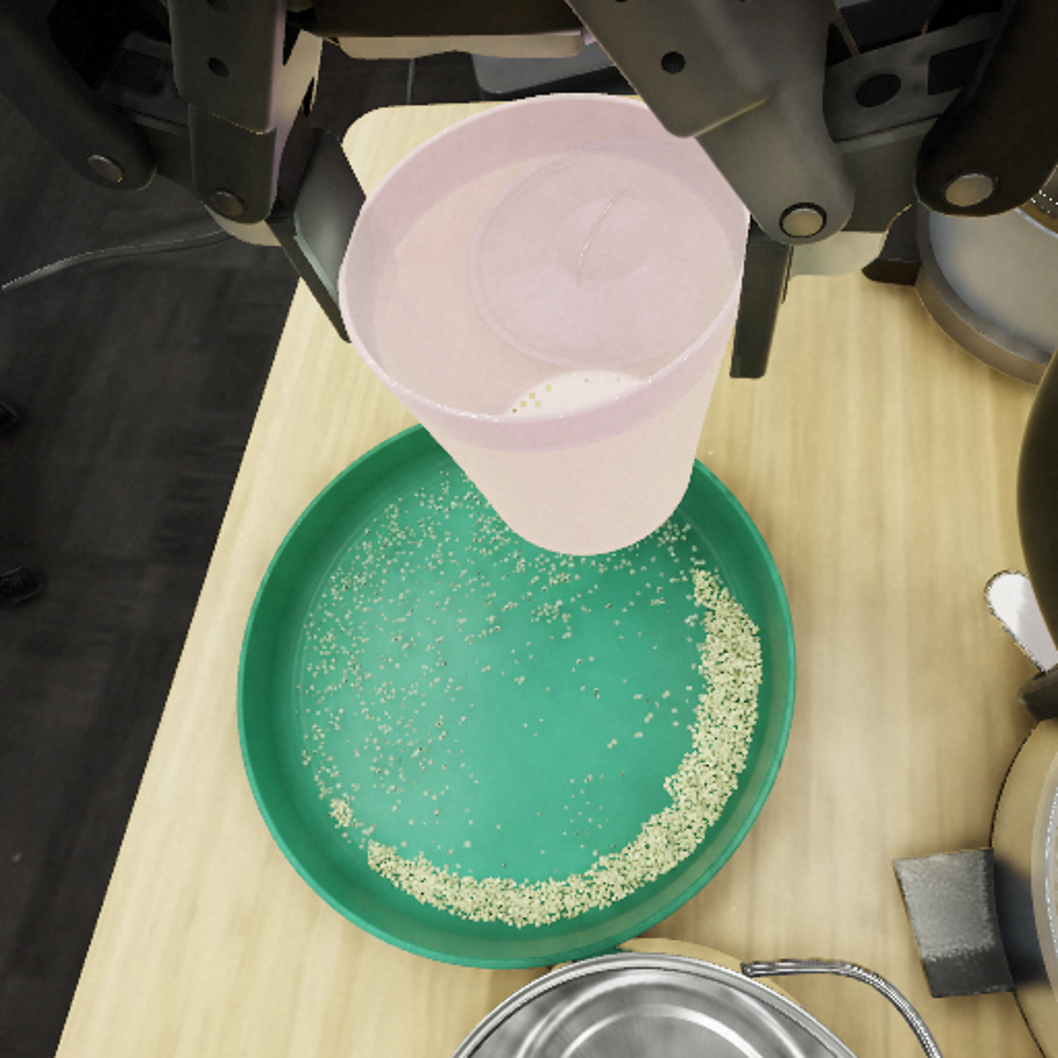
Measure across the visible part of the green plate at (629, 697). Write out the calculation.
Actual size ≈ 18.5 cm
Edges: (238, 671), (788, 737)
Size in the image = sqrt((788 - 238)^2 + (737 - 671)^2) = 554 px
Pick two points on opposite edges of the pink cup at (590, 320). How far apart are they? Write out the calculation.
Actual size ≈ 8.2 cm
Edges: (430, 138), (698, 443)
Size in the image = sqrt((698 - 430)^2 + (443 - 138)^2) = 406 px
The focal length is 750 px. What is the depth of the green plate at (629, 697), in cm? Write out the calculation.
Distance from the camera = focal length * actual size / size in the image = 750 * 18.5 / 554 = 25.0 cm
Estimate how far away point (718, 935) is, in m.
0.225
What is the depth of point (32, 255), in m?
1.594
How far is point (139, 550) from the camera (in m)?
1.272
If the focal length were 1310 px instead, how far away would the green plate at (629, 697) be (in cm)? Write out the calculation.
Distance from the camera = focal length * actual size / size in the image = 1310 * 18.5 / 554 = 43.7 cm
